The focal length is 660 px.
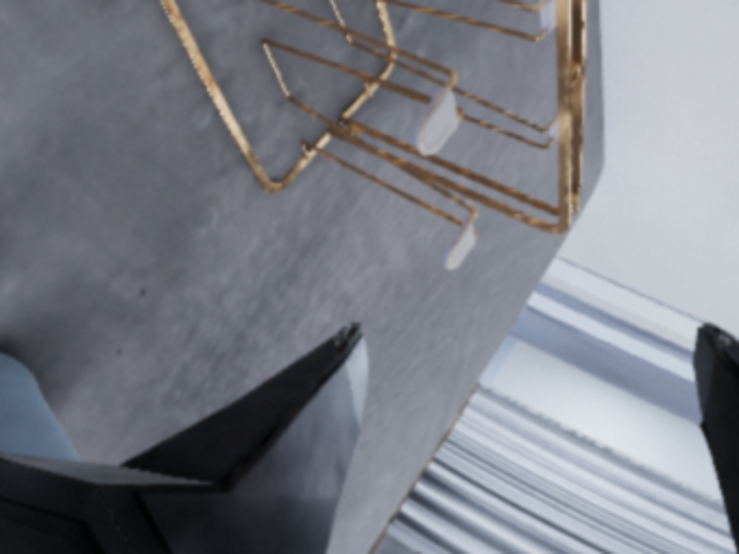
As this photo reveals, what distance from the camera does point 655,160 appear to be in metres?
0.862

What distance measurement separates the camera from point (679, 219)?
3.138 feet

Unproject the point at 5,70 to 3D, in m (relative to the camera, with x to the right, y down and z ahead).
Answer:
(-0.155, -0.077, 0.239)

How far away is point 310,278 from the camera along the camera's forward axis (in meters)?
0.485

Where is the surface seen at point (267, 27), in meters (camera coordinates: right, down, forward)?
(-0.059, -0.132, 0.339)

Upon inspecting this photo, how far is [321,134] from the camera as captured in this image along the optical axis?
0.419 metres

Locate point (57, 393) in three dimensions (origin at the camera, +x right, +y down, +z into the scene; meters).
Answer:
(-0.175, 0.067, 0.340)

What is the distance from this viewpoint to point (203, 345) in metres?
0.424

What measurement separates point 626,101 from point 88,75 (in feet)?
2.321

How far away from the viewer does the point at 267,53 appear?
1.122 feet

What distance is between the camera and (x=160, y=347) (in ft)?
1.285

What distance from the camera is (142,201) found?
332 millimetres

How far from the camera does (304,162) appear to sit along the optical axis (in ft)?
1.356
